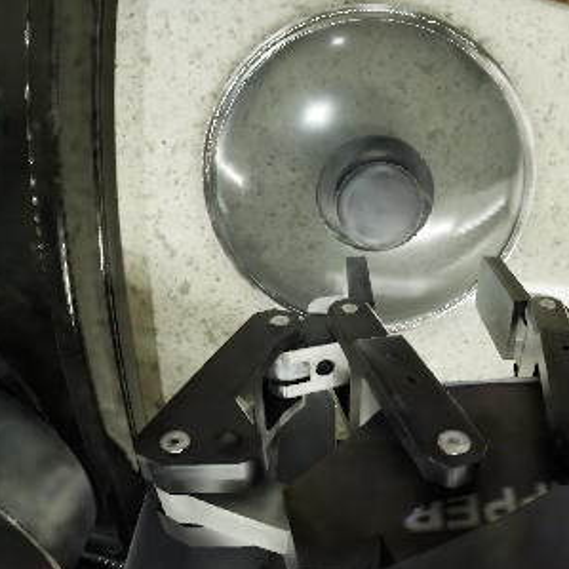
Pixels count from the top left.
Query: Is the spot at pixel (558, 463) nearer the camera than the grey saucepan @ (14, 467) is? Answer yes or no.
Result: Yes.
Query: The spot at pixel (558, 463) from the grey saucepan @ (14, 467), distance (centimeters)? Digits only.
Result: 28.4
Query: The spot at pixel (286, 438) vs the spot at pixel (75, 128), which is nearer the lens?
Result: spot at pixel (75, 128)
